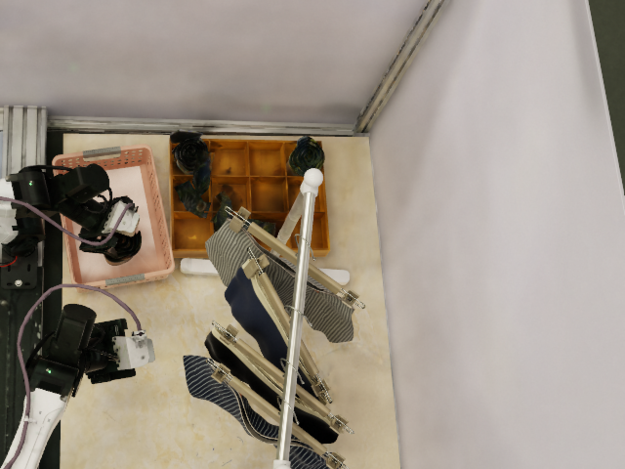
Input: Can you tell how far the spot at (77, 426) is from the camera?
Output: around 181cm
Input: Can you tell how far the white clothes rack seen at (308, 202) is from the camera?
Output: around 148cm
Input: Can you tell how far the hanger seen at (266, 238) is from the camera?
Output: around 153cm
